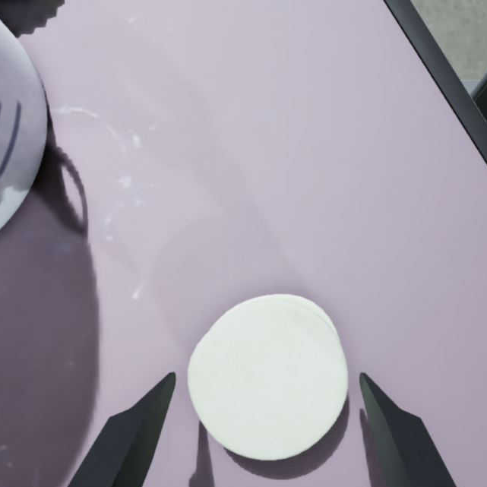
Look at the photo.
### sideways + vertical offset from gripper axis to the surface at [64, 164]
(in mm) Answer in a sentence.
The planar move that aligns the end effector with the surface at [64, 164] is 120 mm left and 88 mm up.

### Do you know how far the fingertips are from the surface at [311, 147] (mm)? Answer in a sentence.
Right now, the surface at [311, 147] is 126 mm from the gripper tips.

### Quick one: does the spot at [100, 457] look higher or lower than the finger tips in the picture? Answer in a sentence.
In the picture, the spot at [100, 457] appears lower than the finger tips.

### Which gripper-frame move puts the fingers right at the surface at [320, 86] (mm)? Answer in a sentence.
Relative to the jaws and in their own frame, the surface at [320, 86] is 31 mm right, 132 mm up and 93 mm forward.

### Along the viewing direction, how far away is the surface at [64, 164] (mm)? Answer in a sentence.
Looking through the camera, the surface at [64, 164] is about 190 mm away.

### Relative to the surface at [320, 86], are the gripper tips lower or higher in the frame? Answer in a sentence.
In the frame, the gripper tips appear lower than the surface at [320, 86].

